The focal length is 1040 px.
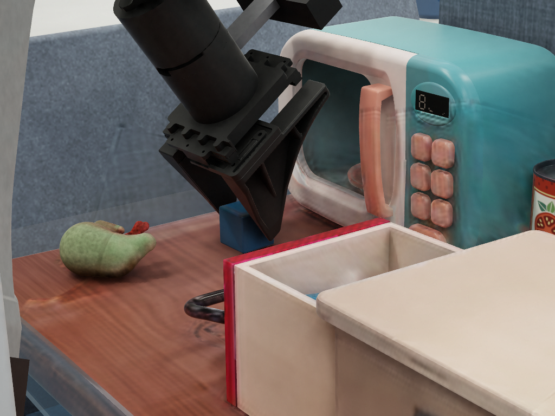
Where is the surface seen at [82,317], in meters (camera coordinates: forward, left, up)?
(0.697, 0.131, -0.074)

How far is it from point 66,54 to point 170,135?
16.4cm

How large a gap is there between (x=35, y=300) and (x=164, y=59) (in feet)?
0.625

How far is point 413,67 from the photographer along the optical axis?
2.372ft

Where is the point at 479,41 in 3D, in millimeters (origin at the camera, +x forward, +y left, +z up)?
(768, -150, 123)

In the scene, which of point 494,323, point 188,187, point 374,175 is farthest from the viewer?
point 188,187

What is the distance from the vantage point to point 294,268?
57.5 cm

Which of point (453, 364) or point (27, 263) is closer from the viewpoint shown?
point (453, 364)

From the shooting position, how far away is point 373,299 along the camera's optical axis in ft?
1.536

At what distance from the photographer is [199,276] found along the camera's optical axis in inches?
29.77

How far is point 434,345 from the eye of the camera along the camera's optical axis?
427 mm

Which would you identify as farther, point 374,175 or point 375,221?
point 374,175

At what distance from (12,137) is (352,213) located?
1.496 feet

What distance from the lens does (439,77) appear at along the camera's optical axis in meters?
0.705

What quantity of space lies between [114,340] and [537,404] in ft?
1.136

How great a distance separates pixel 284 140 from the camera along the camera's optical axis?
762 millimetres

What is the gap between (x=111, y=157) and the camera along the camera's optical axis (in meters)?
0.907
